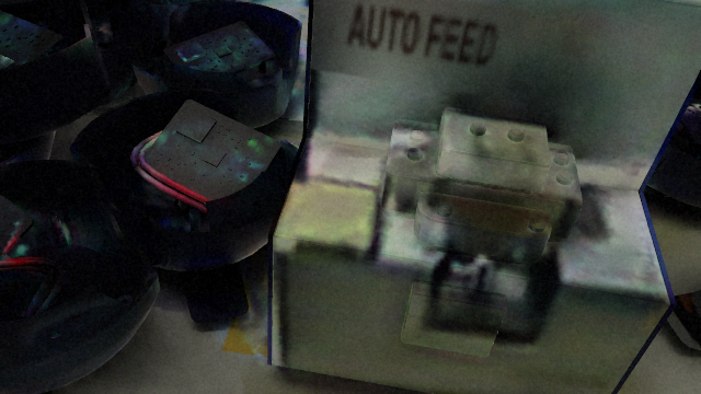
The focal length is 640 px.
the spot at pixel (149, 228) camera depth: 9.9 inches
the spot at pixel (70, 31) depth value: 12.4 inches
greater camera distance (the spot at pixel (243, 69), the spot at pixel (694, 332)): The spot at pixel (243, 69)
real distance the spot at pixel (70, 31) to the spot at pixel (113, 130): 2.3 inches
